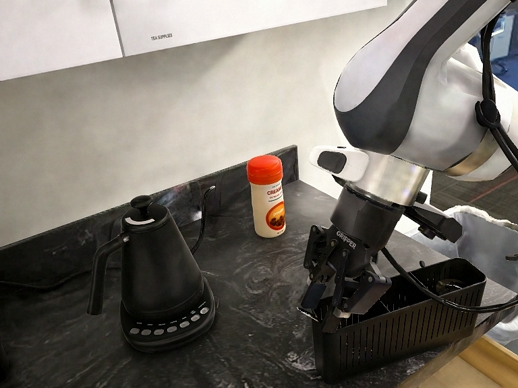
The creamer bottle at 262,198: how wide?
0.067 metres
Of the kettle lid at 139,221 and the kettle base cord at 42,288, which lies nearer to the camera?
the kettle lid
